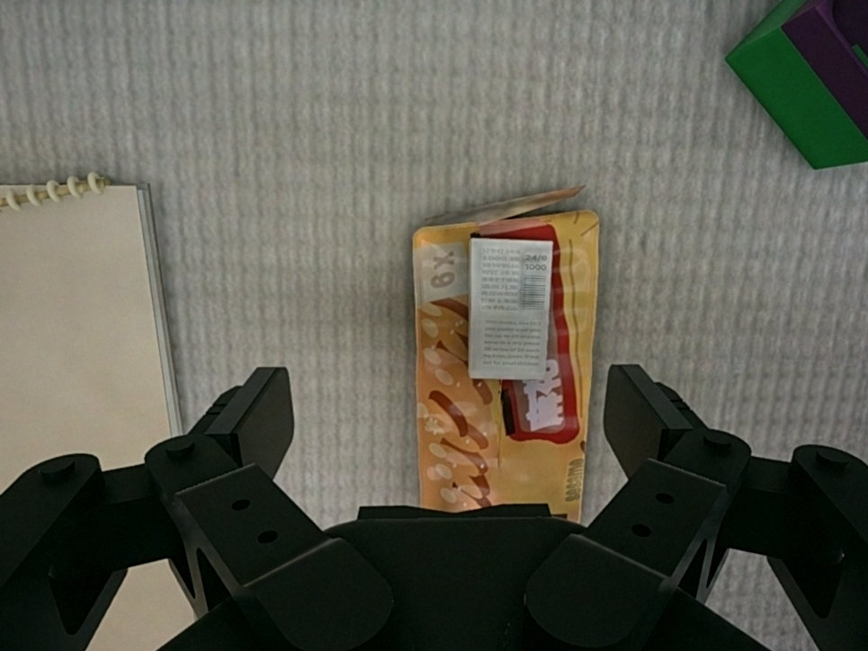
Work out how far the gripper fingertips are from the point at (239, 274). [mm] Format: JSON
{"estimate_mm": 131}
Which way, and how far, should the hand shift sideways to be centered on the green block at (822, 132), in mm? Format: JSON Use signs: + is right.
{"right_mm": 148}
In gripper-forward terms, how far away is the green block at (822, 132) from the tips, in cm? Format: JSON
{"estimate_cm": 8.6}
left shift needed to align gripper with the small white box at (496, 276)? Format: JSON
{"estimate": false}
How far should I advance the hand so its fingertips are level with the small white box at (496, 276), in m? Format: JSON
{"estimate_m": 0.062}
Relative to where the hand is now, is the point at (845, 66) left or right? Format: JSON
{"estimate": "right"}
